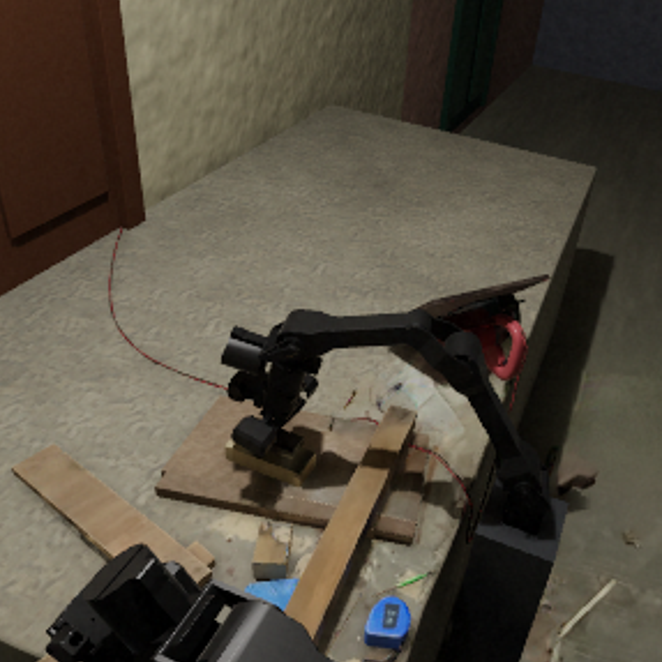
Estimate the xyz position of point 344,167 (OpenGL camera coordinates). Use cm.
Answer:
(6.0, 57.9, -243.2)

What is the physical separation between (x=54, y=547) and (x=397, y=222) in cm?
132.7

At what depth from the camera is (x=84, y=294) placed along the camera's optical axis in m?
1.73

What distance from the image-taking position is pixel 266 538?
1.13 metres

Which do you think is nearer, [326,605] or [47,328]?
[326,605]

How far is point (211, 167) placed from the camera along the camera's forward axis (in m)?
2.32

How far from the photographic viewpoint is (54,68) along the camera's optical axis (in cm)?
161.4

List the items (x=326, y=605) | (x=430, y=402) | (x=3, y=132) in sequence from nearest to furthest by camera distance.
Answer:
1. (x=326, y=605)
2. (x=430, y=402)
3. (x=3, y=132)

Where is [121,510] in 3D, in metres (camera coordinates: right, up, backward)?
(-0.329, -0.287, -1.184)

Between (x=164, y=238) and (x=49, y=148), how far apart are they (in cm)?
38.2

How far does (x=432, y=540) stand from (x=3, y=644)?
0.64 m

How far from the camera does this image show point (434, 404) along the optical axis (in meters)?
1.45

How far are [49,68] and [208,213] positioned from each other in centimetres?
60.3

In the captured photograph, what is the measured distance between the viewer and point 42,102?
5.305 feet

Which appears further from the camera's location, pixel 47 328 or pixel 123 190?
pixel 123 190

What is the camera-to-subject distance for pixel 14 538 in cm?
117.3

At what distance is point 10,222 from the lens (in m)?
1.65
